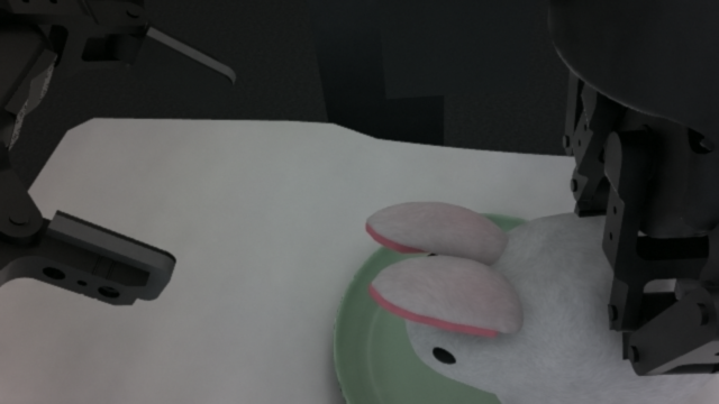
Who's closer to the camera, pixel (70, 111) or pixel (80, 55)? Pixel (80, 55).
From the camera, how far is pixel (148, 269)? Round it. 19 centimetres.
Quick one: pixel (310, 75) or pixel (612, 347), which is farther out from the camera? Pixel (310, 75).
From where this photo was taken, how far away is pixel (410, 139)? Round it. 76 centimetres.
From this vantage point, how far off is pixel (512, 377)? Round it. 22 centimetres.
